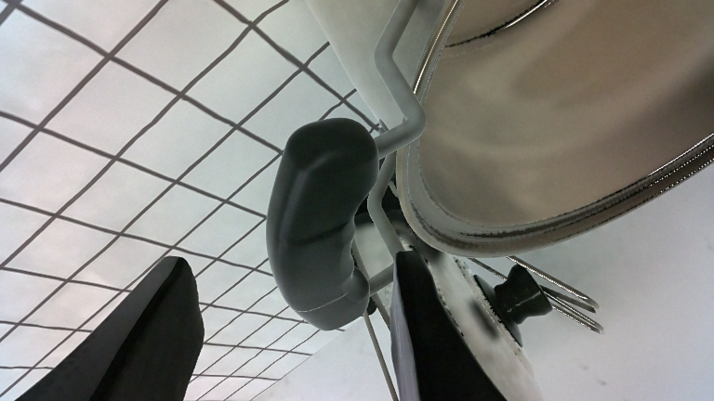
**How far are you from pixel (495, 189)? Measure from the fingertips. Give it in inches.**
About 6.0 inches

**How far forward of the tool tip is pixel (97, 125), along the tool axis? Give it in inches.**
About 5.3 inches

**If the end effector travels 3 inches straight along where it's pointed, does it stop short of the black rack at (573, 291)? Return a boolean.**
True

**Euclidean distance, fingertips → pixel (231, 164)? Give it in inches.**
About 7.9 inches

